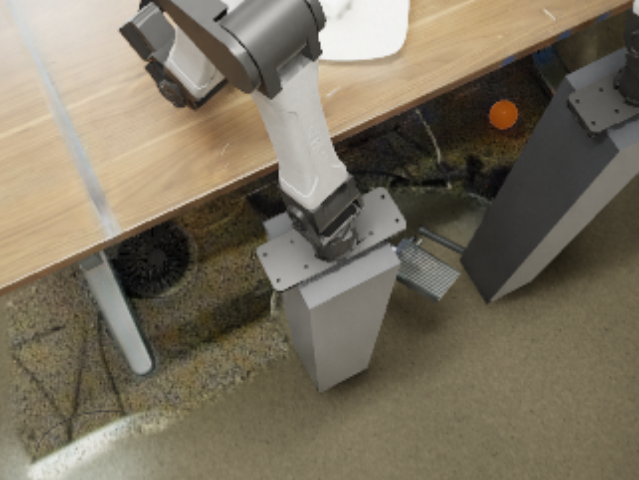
Prompt: How far is pixel (430,431) from where the picture was taken? Use m.
Response: It's about 1.69 m away.

Prompt: how much further is pixel (488,275) than pixel (148,156) from the cam
Use m.
Response: That's about 0.70 m.

Prompt: I'm checking: the floor fan at (172,253) further than 0.87 m from the camera?
Response: yes

Prompt: How far from the camera would you say pixel (500,160) is? Use m.
Response: The camera is 1.93 m from pixel (500,160).

